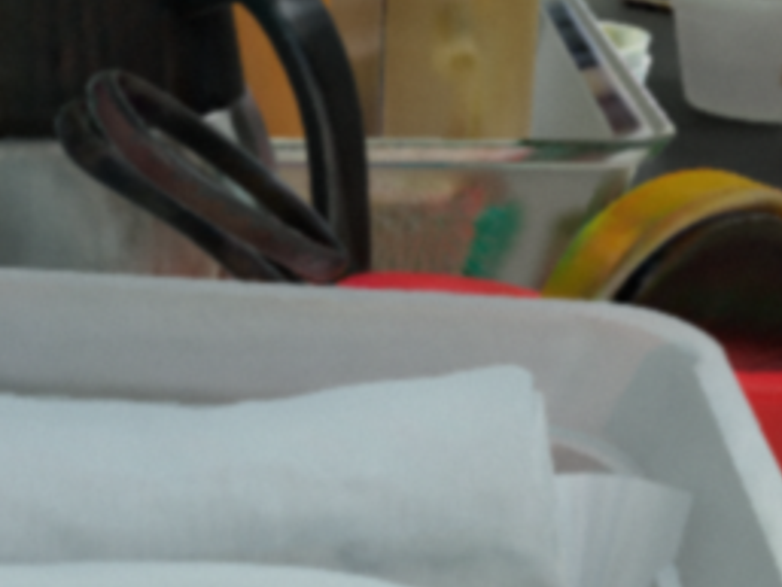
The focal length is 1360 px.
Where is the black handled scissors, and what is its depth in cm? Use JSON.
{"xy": [159, 184], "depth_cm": 27.6}
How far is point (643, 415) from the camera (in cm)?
24.2
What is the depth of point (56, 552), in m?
0.207
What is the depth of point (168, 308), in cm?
25.7
